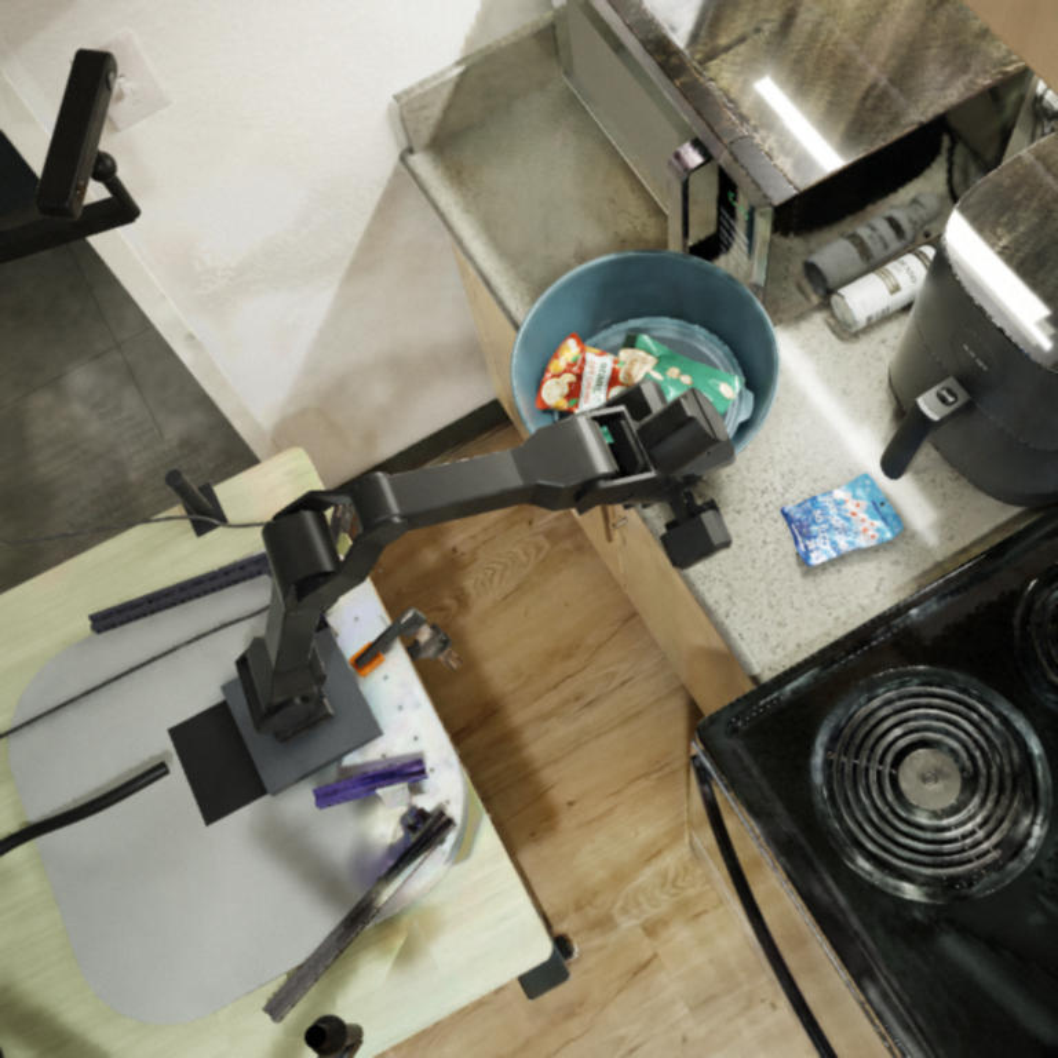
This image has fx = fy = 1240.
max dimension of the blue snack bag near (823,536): 0.11 metres.
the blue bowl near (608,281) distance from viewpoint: 1.45 metres.
